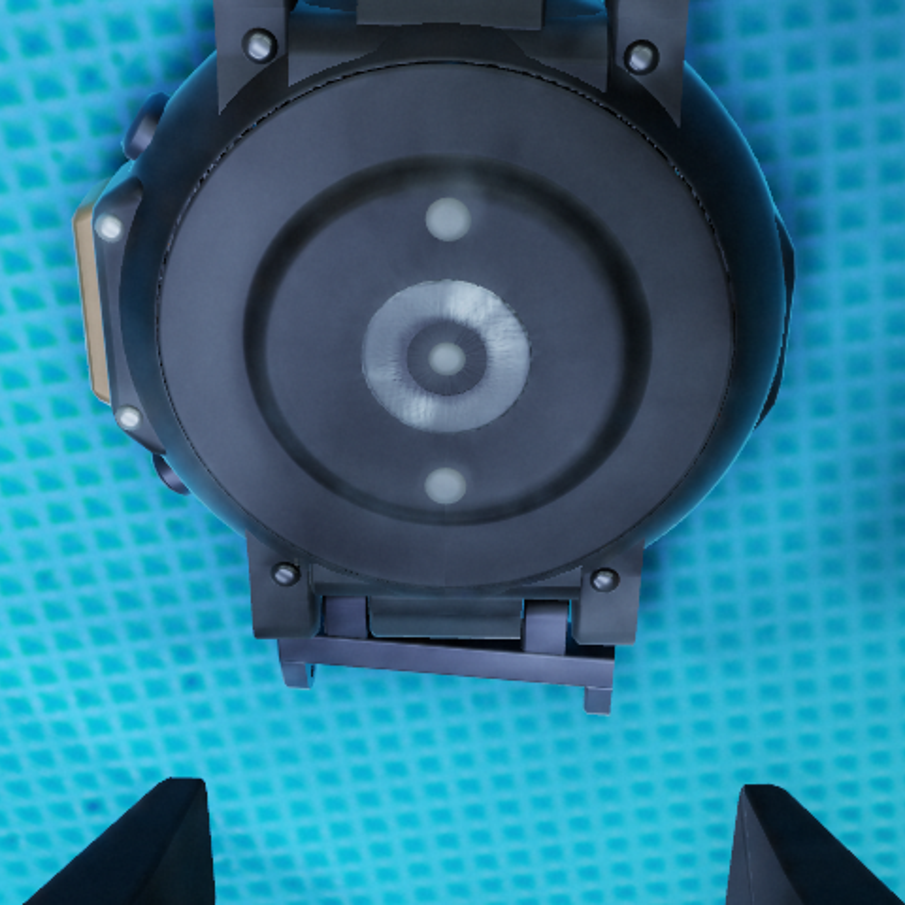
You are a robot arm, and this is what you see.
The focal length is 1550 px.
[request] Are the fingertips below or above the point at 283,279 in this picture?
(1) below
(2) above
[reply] (1) below
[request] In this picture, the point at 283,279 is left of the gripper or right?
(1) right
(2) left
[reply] (2) left
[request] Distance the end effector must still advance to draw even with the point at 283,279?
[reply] 0.7 centimeters
